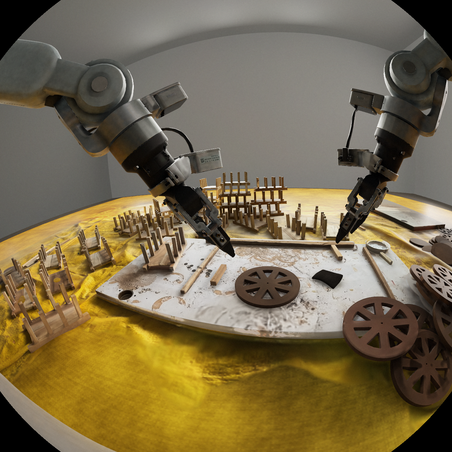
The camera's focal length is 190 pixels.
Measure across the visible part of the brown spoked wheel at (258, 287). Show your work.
True size: about 12.6 cm
Opposite edges: (234, 287), (300, 287)
Size in pixels = 300 - 234 = 66 px
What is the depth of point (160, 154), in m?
0.211
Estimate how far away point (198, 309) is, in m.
0.319
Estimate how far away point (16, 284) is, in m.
0.330
